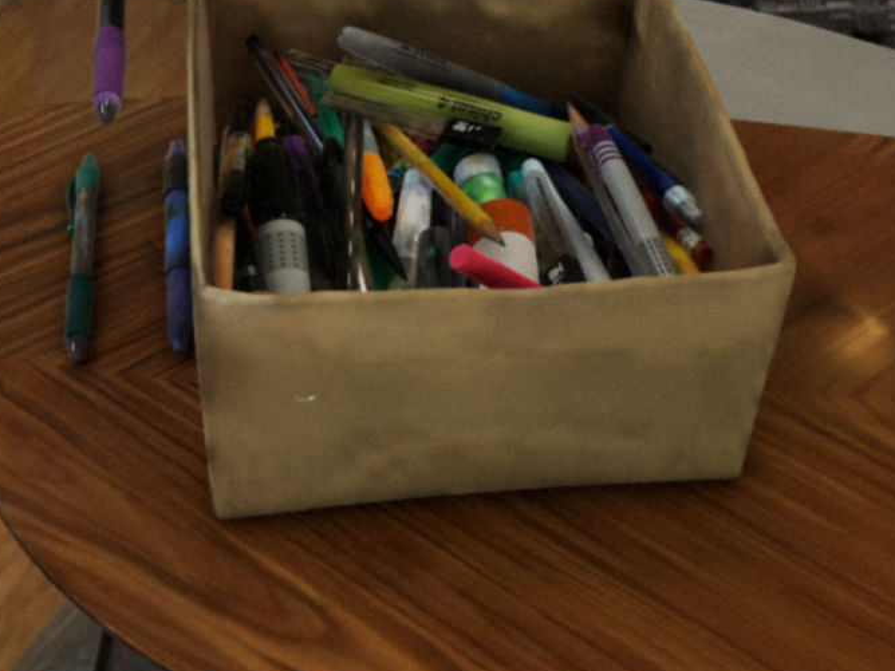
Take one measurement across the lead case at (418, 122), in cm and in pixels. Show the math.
Physical span ≈ 8.0 cm
Endpoints: (320, 98), (496, 141)
Span in the image = √((496 - 320)² + (141 - 98)²) = 181 px
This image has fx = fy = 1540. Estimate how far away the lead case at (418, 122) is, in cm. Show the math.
Distance from the camera = focal length × physical span / span in the image = 1540 × 8.0 / 181 = 68.1 cm
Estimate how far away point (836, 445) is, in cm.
60.8
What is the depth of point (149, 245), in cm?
66.9
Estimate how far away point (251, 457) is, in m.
0.536
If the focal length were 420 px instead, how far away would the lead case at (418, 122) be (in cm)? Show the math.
Distance from the camera = focal length × physical span / span in the image = 420 × 8.0 / 181 = 18.6 cm
